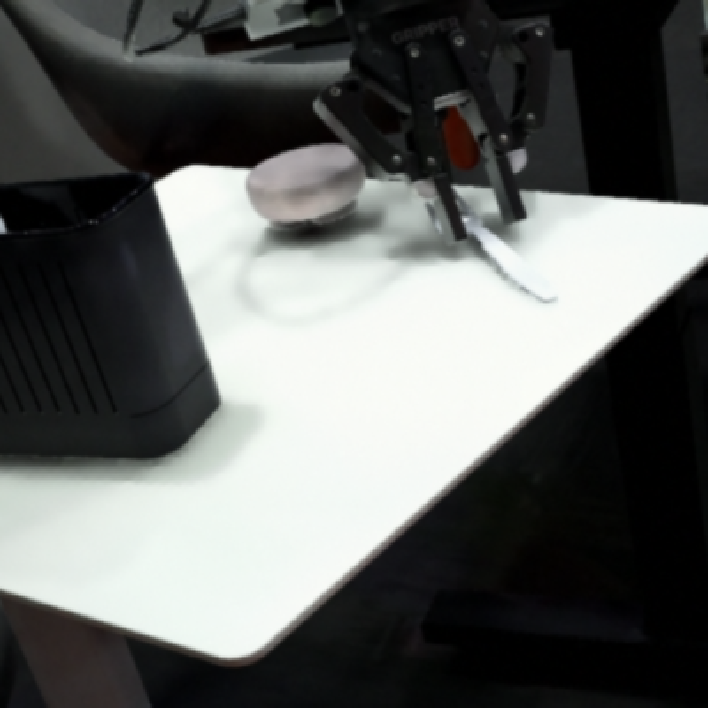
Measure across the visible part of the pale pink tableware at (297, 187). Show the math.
Physical size ≈ 7.3 cm
Endpoints: (248, 197), (366, 175)
Size in the image = √((366 − 248)² + (197 − 175)²) = 120 px
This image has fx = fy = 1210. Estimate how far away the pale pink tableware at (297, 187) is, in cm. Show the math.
Depth = focal length × physical size / size in the image = 1210 × 7.3 / 120 = 73.6 cm
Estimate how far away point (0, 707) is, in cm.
88.5
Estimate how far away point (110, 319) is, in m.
0.49
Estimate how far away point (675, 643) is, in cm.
119.6
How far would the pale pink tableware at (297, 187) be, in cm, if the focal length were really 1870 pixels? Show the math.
Depth = focal length × physical size / size in the image = 1870 × 7.3 / 120 = 113.8 cm
